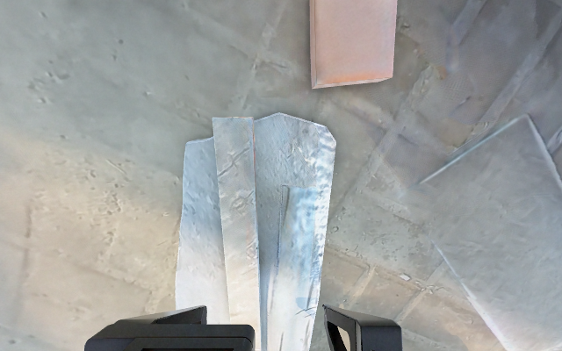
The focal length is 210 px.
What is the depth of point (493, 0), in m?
0.251
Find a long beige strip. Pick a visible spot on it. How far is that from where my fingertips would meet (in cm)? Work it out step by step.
Where the fingertips would meet: at (265, 313), depth ≈ 16.2 cm
Long beige strip: at (242, 164), depth ≈ 21.8 cm
Forward = object depth − fingertip depth = 21.8 − 16.2 = 5.6 cm
Right of the fingertips ≈ -2.8 cm
Down from the fingertips ≈ -11.9 cm
Distance = √(forward² + right² + down²) = √(5.6² + (-2.8)² + (-11.9)²) = 13.4 cm
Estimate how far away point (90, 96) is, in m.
0.281
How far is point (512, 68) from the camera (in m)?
0.272
